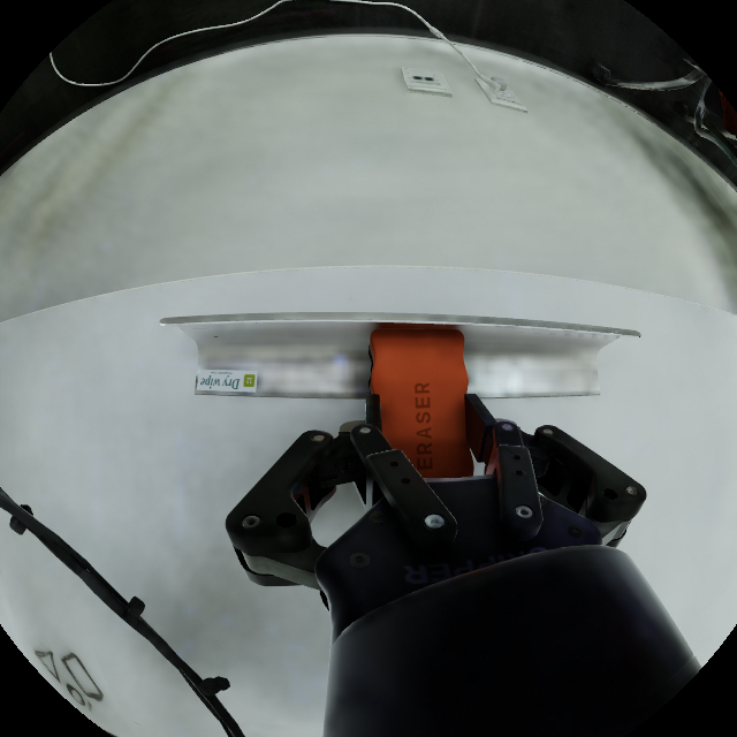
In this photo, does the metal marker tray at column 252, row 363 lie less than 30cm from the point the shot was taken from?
yes

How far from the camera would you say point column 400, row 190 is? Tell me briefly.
Estimated at 27.8cm.

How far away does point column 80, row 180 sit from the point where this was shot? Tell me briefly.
That's 30.2cm.

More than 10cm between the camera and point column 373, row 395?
yes

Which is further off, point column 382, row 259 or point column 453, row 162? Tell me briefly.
That's point column 453, row 162.

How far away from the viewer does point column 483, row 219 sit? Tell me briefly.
Depth: 27.3cm.

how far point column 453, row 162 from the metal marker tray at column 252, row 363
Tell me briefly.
The distance is about 30.9cm.

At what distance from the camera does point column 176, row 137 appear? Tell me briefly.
Roughly 31.3cm.

